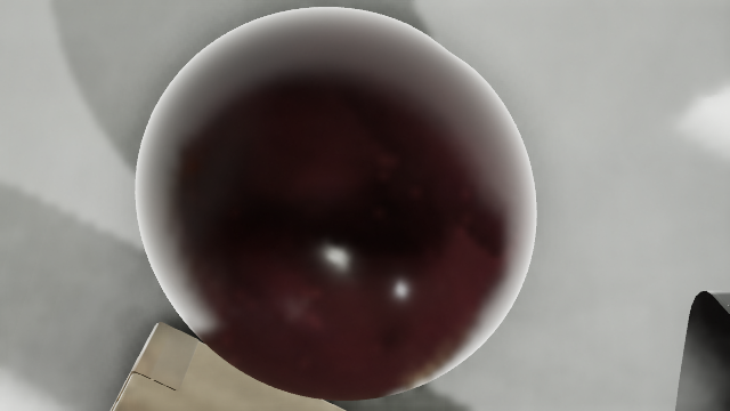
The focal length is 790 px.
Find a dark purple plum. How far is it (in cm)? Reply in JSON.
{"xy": [384, 211], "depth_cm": 8.5}
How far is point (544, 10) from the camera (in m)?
0.126
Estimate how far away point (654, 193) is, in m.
0.136
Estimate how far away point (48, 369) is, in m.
0.147
